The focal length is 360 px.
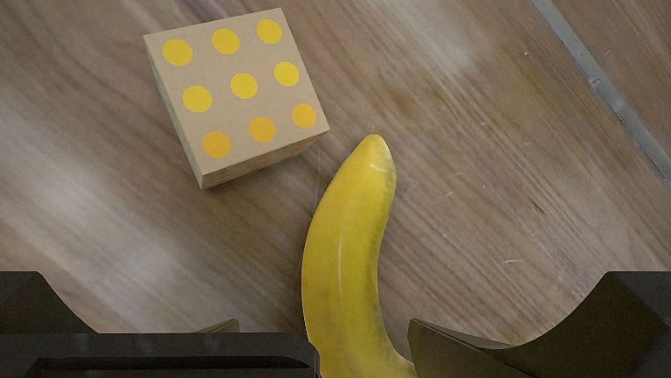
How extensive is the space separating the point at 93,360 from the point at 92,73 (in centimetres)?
18.0

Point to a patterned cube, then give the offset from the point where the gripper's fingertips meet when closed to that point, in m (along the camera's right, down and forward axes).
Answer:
[268,114], offset (-0.022, -0.090, -0.012)

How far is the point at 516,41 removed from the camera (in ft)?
0.908

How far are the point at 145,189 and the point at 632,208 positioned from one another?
0.369 m

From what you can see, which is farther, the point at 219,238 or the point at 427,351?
the point at 219,238

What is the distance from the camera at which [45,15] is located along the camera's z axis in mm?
170

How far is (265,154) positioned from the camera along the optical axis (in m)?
0.144

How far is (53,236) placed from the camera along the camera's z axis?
162mm

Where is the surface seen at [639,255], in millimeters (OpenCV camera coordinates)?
(256, 55, 302)

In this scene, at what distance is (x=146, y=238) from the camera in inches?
6.90

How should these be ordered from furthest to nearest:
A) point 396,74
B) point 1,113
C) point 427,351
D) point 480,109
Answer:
1. point 480,109
2. point 396,74
3. point 1,113
4. point 427,351

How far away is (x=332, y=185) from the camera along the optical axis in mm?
192

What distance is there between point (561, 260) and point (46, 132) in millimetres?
330

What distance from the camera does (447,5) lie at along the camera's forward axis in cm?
25.6

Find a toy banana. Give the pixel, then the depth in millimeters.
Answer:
[339, 278], 171 millimeters

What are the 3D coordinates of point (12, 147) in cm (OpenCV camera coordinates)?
(-14.4, -1.8, 16.0)

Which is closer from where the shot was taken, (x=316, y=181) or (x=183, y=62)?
(x=183, y=62)

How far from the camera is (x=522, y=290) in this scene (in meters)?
0.254

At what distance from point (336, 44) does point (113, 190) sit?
149 millimetres
